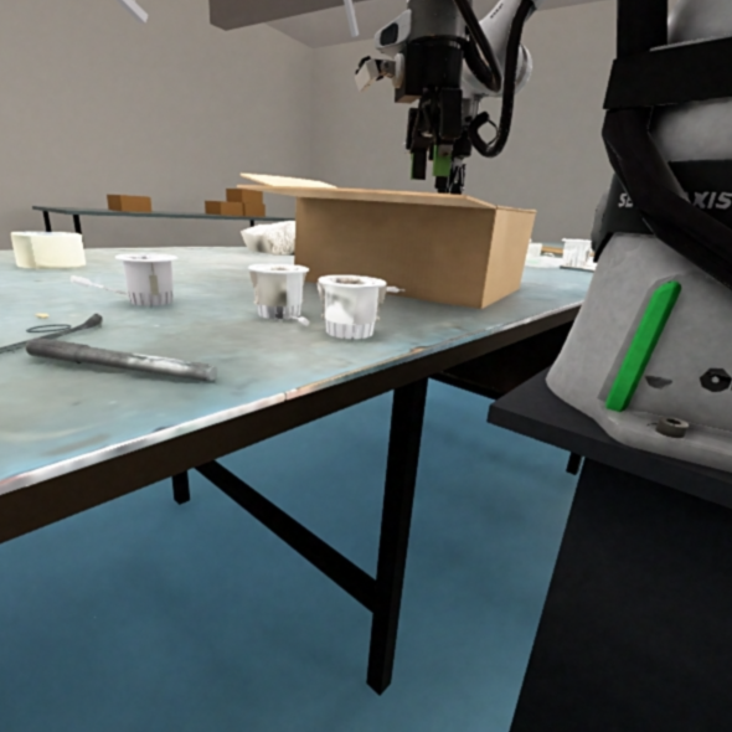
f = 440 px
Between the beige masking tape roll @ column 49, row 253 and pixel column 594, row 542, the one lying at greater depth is the beige masking tape roll @ column 49, row 253.
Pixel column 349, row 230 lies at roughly 67.9 cm from the camera.
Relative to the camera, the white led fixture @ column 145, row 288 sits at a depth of 49.8 cm.
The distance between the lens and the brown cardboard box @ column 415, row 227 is 62.6 cm.
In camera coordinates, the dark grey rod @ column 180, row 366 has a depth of 30.0 cm.
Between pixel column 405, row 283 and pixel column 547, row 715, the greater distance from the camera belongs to pixel column 405, row 283.
